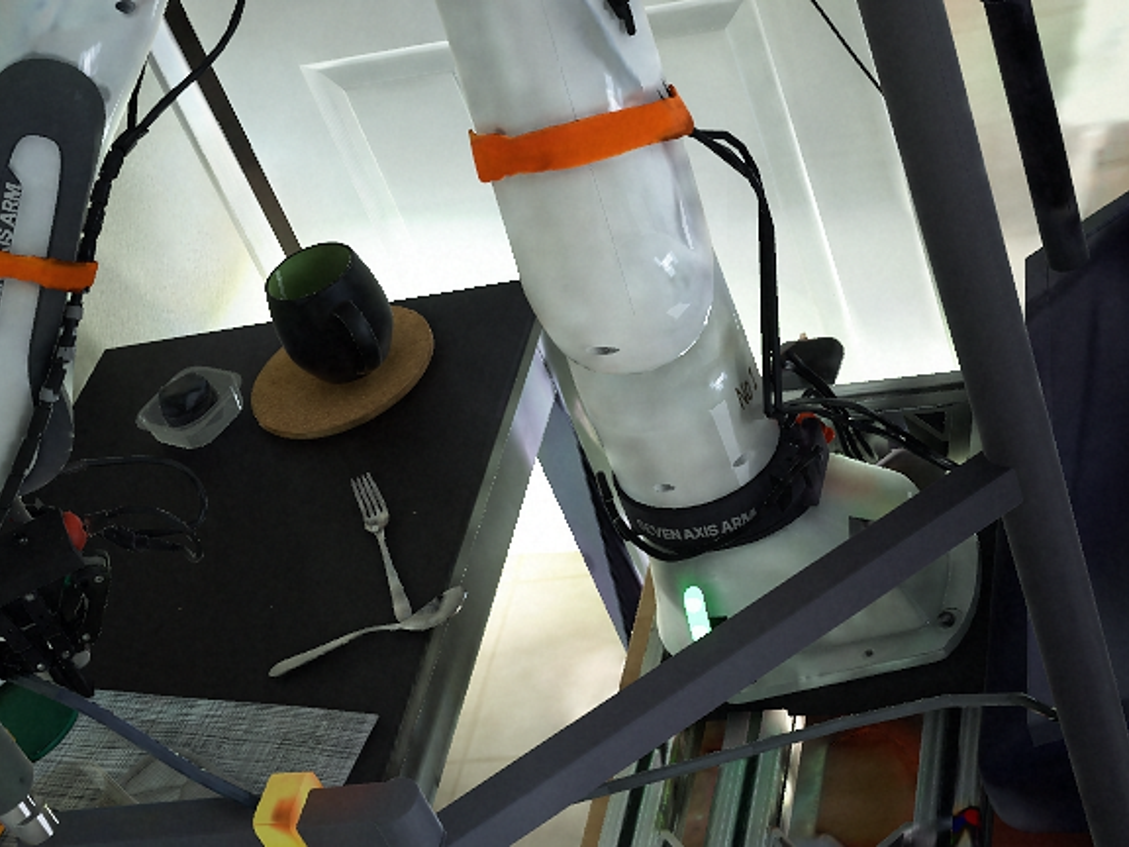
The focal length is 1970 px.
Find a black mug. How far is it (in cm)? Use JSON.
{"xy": [345, 324], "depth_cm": 173.7}
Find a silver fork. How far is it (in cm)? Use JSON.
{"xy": [398, 604], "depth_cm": 156.2}
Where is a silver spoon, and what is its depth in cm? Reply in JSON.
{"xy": [430, 612], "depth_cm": 154.2}
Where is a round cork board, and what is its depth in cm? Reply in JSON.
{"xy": [281, 402], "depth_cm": 183.6}
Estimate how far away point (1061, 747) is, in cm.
116.0
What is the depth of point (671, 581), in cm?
129.0
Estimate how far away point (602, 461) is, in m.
1.966
